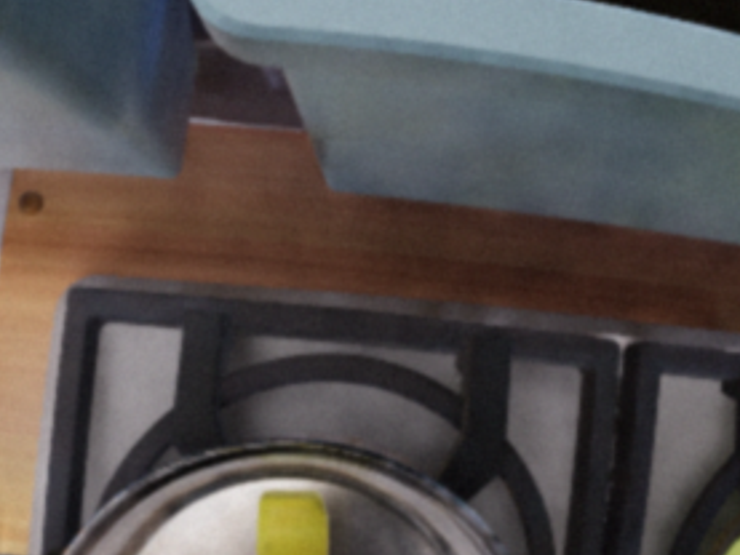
Need the closer of the point at (201, 553) and the point at (605, 553) to the camera.
=> point at (201, 553)
Can you estimate how far the point at (142, 57) is from the point at (543, 390)? (in cm) Leave out the unit.
=> 13.2
Which is closest to the camera between the point at (687, 166) and the point at (543, 390)?
=> point at (687, 166)
Which of these two is further from the camera: the point at (444, 222), the point at (223, 382)?
=> point at (444, 222)
